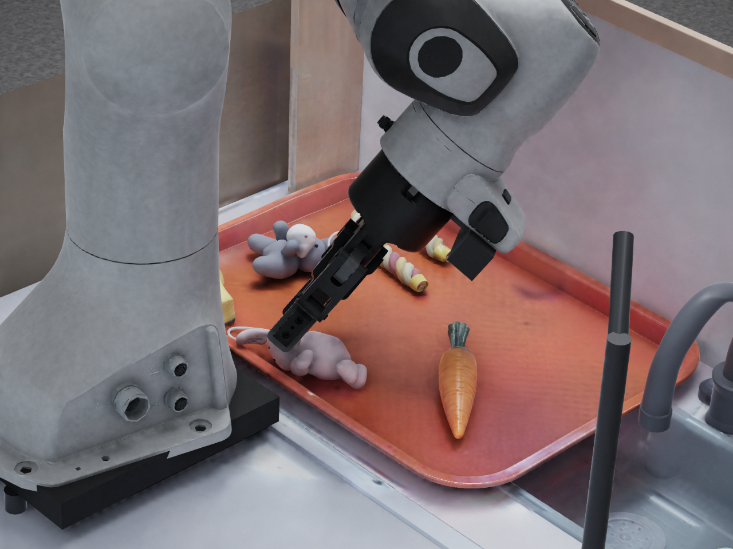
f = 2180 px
Q: ok so the spot at [75, 350] and the gray plush toy at [281, 253], which one is further away from the camera in this shot
A: the gray plush toy at [281, 253]
Q: Checking: how far is the pink plush toy at [327, 355] from my camera right now? No need to be exact.
A: 1.7 m
Q: The spot at [433, 247] farther than the spot at [61, 337] by? No need to be exact.
A: 0.3 m
Q: what is distance of the spot at [131, 407] to the camera
No need to be exact.
A: 1.6 m
Q: depth from camera for the carrot at [458, 393]
No need to be exact.
A: 1.7 m
Q: Find the depth of the spot at [134, 268]. No need to be exact.
A: 1.5 m
